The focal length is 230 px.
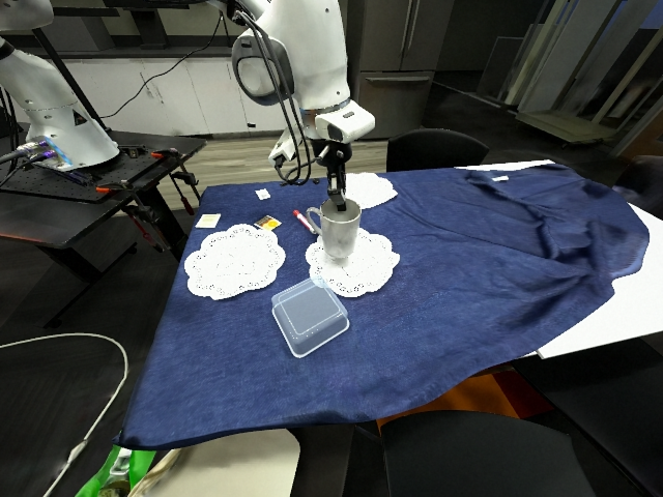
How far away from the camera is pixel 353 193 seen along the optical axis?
32.80 inches

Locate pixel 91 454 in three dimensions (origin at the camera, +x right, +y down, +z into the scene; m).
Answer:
(-0.935, 0.801, 0.881)

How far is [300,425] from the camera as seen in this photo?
381 millimetres

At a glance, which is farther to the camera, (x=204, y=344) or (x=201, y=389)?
(x=204, y=344)

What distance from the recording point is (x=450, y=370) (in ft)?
1.379

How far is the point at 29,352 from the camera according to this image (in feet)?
3.722

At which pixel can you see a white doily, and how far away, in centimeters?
(225, 283), 55.2 centimeters

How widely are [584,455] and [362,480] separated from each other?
898mm

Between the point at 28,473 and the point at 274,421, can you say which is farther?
the point at 28,473

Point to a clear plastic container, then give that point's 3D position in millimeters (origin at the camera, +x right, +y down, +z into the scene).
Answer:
(324,318), at (-13, 135, 435)

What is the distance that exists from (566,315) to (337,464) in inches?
24.59

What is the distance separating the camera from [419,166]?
121.8 centimetres

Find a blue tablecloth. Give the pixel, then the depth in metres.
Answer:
(535, 229), 0.716 metres

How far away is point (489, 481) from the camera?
534 mm

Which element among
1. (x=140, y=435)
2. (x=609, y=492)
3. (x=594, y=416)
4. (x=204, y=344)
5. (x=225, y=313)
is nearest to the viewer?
(x=140, y=435)

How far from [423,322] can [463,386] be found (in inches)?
33.54

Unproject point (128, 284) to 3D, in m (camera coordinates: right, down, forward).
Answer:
(-1.275, 0.225, 1.423)

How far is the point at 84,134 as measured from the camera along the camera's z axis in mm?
623

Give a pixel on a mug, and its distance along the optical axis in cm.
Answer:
(337, 238), 50.0 cm

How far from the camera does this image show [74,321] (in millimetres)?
1249

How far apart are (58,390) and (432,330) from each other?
161.9cm
